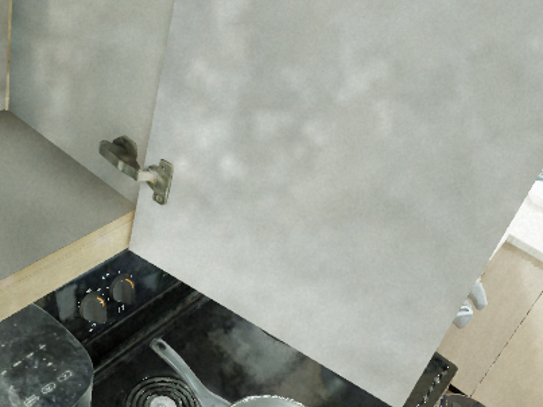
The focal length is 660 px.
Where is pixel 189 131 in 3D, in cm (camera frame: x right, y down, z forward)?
(-9.6, -8.4, 76.2)

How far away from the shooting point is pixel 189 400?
1360 mm

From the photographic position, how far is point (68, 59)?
84.0 cm

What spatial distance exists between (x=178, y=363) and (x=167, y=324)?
194 millimetres

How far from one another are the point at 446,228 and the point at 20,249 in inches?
18.61

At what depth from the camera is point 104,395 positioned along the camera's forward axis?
1.33 meters

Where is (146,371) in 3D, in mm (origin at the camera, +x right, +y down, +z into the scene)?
(-264, 352, 1400)

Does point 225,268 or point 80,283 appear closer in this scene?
point 225,268

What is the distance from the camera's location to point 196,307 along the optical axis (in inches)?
61.33

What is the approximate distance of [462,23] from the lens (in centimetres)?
57.6

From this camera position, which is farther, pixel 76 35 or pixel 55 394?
pixel 55 394

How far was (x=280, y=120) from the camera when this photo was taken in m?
0.70

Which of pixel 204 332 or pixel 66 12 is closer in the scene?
pixel 66 12

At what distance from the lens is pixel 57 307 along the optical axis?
45.01 inches

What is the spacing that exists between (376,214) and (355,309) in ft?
0.42

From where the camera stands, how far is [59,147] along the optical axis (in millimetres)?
923

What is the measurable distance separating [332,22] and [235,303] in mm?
389
